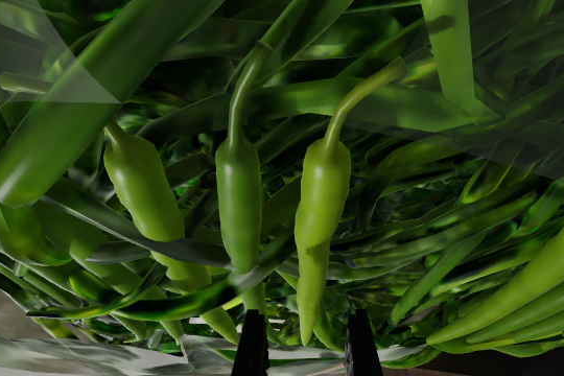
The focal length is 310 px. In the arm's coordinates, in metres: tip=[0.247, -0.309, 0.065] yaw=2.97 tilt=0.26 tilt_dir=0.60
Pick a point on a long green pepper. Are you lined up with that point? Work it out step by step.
Long green pepper: at (154, 215)
Going straight down, the gripper lands at: (317, 277)
Offset right in the image ≈ -0.047 m
Offset up in the image ≈ 0.044 m
Image right, in the arm's axes = (cos(yaw), sin(yaw)) = (cos(2.97), sin(2.97)) = (-0.985, 0.171)
Image up, in the arm's axes = (-sin(yaw), cos(yaw)) = (-0.171, -0.985)
Move = offset right * image right + offset up * image up = -0.047 * (-0.985, 0.171) + 0.044 * (-0.171, -0.985) = (0.039, -0.051) m
Target = tip + move = (0.247, -0.309) + (0.039, -0.051) = (0.286, -0.360) m
Distance to move = sqrt(0.039^2 + (-0.051)^2) = 0.064 m
Lined up (within 0.02 m)? 0.064 >= 0.02, so no
